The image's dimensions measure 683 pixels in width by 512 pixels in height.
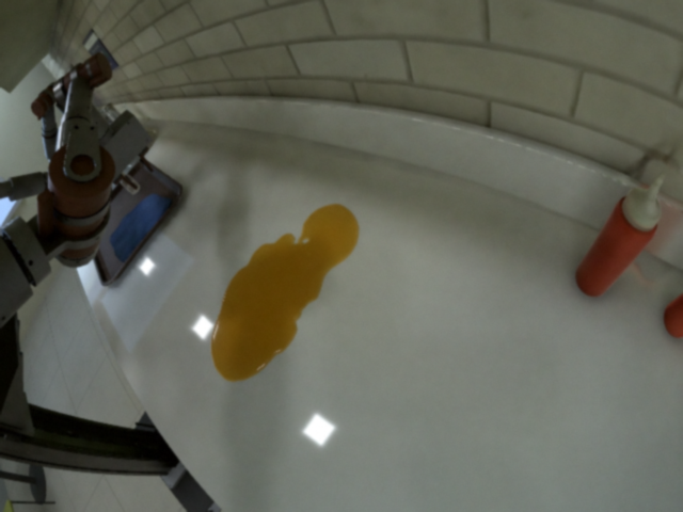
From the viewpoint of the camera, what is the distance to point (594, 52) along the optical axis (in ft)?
0.615

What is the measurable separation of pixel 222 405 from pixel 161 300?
251mm

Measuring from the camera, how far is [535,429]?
25.8 cm

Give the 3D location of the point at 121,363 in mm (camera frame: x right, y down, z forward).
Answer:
(-418, 204, 471)

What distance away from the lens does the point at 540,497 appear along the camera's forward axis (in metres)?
0.215

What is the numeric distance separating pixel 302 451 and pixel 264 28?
0.619 meters

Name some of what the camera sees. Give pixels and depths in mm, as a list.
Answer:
- brownish-yellow spill (273, 326): 418 mm
- red squeeze bottle (619, 242): 216 mm
- blue cloth (148, 208): 676 mm

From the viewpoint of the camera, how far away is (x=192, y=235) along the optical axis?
577mm

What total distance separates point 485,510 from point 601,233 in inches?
12.40

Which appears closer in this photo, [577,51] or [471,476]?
[577,51]

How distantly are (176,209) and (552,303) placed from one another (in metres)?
0.729

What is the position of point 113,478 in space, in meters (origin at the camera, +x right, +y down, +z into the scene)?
(-1.392, 1.359, 1.215)

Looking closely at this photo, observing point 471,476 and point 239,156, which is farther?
point 239,156

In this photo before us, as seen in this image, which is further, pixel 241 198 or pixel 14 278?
pixel 241 198

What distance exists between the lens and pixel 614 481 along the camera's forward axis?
18.7 cm

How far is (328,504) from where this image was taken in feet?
0.917

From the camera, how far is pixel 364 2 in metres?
0.295

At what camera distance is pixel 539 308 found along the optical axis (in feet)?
1.059
